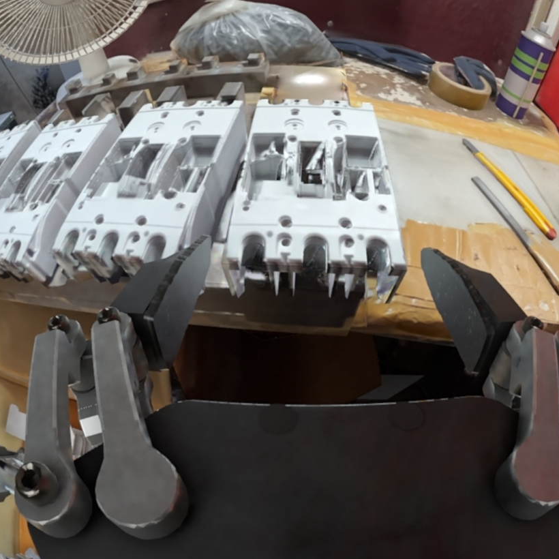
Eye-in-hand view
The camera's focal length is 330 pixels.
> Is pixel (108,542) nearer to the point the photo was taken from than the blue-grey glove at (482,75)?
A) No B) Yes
B
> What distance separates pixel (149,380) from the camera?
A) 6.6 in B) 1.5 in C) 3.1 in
C
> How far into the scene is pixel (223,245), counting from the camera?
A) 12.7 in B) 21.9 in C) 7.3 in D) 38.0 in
C
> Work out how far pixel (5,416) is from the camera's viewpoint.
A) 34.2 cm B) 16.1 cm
A
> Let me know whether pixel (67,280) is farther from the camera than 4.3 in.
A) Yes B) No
A
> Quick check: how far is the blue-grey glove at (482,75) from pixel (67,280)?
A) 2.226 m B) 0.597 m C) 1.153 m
B
